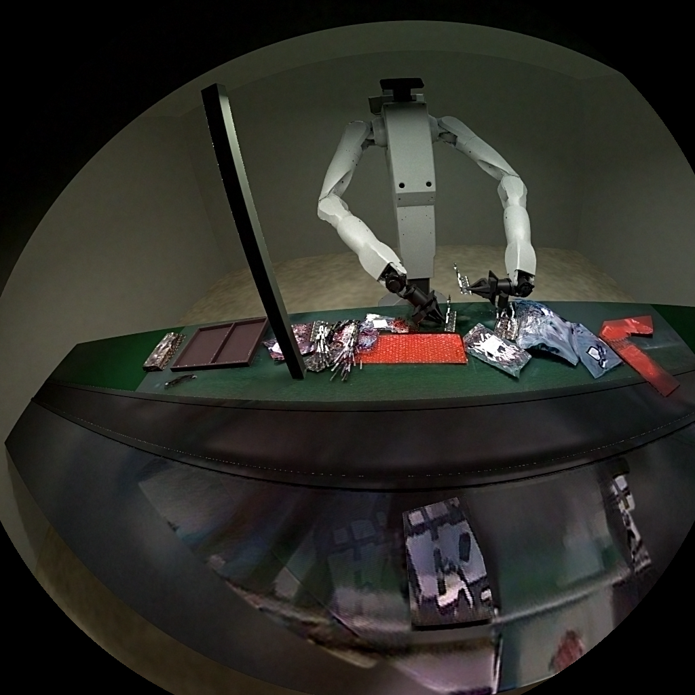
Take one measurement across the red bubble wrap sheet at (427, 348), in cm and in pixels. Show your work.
Real span ≈ 29.7 cm
Opposite edges: (372, 348), (463, 348)
Apparent span = 463 − 372 = 91 px
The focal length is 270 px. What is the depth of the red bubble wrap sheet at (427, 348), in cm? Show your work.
Distance = focal length × real span ÷ apparent span = 270 × 29.7 ÷ 91 = 88.1 cm
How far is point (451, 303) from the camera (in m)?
1.014
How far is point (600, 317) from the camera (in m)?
0.786
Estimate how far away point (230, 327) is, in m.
1.147
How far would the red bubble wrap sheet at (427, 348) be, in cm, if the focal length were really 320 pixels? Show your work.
Distance = focal length × real span ÷ apparent span = 320 × 29.7 ÷ 91 = 104.4 cm
